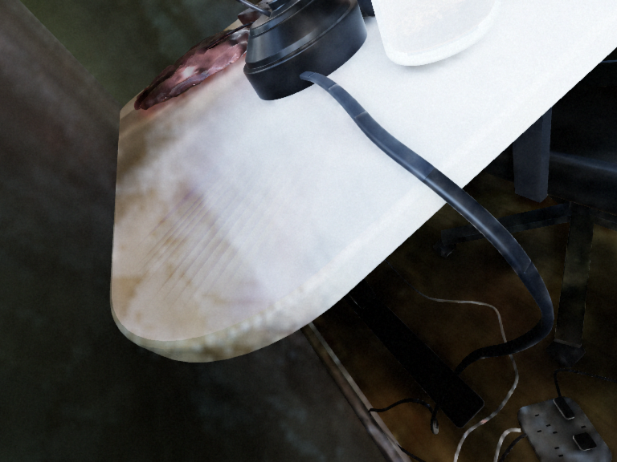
Q: Please report the distance between the lens and the spot at (586, 233).
a) 29.5 cm
b) 13.8 cm
c) 63.1 cm
A: c) 63.1 cm
Q: whether the spot at (373, 250) is farther from the viewer than the spot at (202, 434)
a) Yes
b) No
A: b) No
Q: Could you tell me how far apart the power strip @ (550, 435) and the spot at (202, 434) really are?
a) 99.0 cm
b) 64.2 cm
c) 235.5 cm
d) 152.7 cm
A: b) 64.2 cm
Q: What's the range from the camera to the power strip @ (550, 435)?
a) 106.1 cm
b) 25.7 cm
c) 52.3 cm
d) 215.3 cm
A: c) 52.3 cm
Q: Tell me which of the spot at (300, 191) and the spot at (271, 70) sits nearer to the lens.
a) the spot at (271, 70)
b) the spot at (300, 191)
A: b) the spot at (300, 191)
Q: what is distance of the spot at (579, 3) to the camera
a) 17.2 cm
b) 10.8 cm
A: b) 10.8 cm
